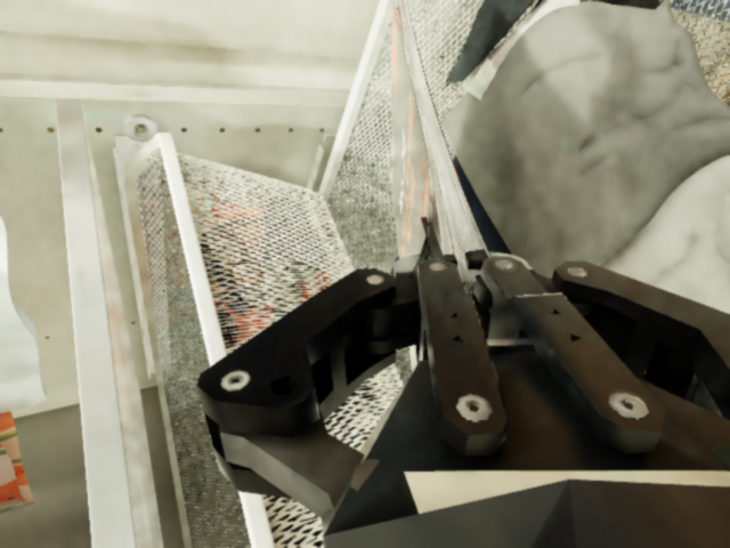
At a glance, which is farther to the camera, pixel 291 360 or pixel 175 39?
pixel 175 39

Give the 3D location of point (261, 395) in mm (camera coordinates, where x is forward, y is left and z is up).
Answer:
(85, 19, -23)

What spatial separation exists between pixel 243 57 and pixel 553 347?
38.0 cm

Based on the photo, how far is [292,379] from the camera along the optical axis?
3.54 inches

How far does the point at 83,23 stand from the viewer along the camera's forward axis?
0.317 m

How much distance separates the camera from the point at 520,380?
9.3cm

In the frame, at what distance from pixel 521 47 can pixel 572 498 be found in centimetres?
33.6

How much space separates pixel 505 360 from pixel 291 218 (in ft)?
0.958

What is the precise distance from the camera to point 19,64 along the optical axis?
0.328 metres

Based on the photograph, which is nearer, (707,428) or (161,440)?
(707,428)

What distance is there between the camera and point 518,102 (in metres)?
0.319

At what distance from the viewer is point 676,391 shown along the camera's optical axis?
112mm

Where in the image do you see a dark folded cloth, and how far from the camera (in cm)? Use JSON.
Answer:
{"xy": [486, 39], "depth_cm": 35.4}

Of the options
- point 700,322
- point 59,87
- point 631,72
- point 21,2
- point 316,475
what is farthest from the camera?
point 59,87

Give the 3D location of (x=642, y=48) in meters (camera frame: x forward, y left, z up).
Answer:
(0.270, -0.164, 0.133)

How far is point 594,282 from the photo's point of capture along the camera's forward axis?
120mm

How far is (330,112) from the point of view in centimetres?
43.6
